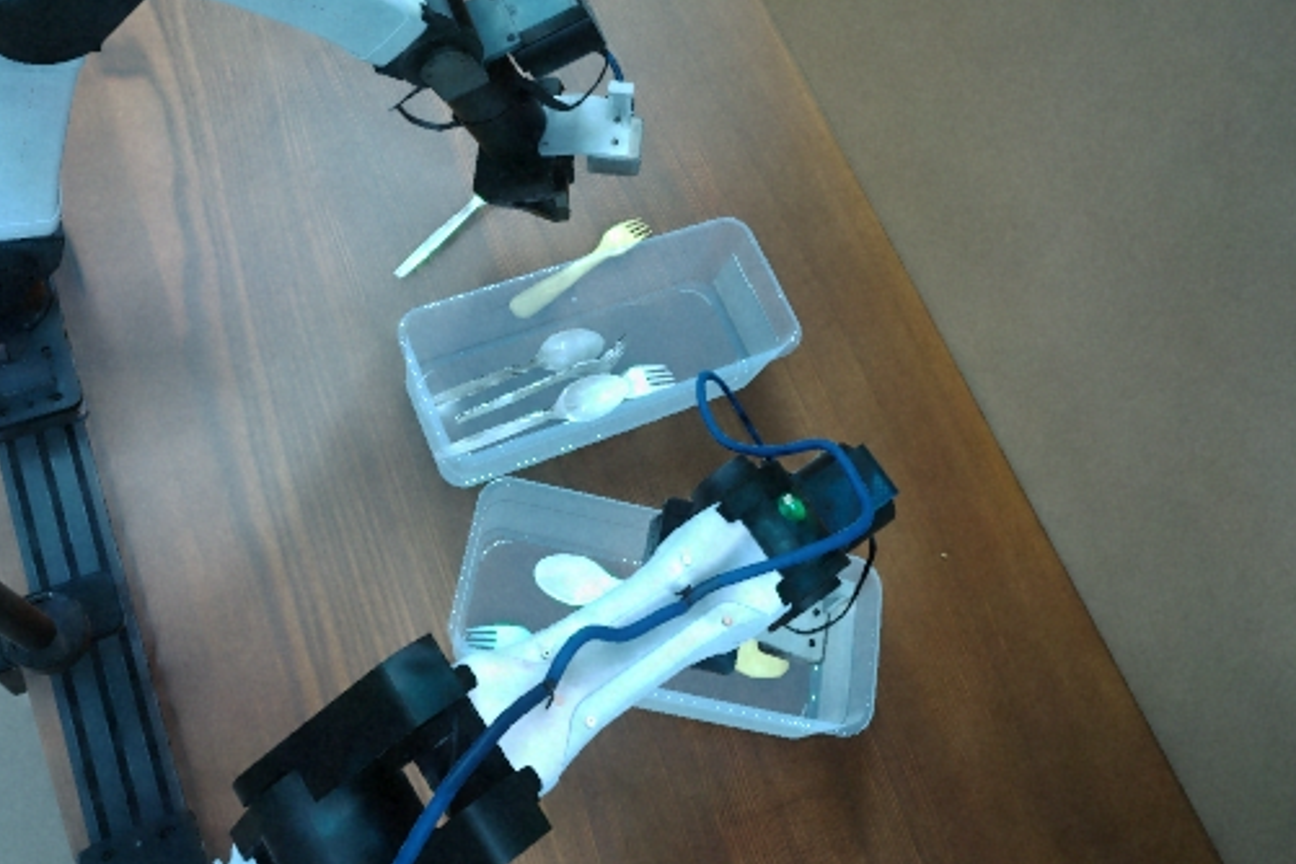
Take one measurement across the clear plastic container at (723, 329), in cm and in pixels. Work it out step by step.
Physical span ~ 14.8 cm
Opposite edges: (569, 261), (628, 429)
Span in pixels = sqrt((628 - 569)**2 + (429 - 261)**2) = 178 px
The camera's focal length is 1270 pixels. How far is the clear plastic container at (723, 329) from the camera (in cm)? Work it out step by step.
Depth = focal length * physical span / span in pixels = 1270 * 14.8 / 178 = 105.6 cm
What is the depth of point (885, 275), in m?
1.23
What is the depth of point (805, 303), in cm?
119.6
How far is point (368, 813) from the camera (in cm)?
52.1
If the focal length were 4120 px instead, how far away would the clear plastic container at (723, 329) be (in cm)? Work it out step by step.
Depth = focal length * physical span / span in pixels = 4120 * 14.8 / 178 = 342.6 cm
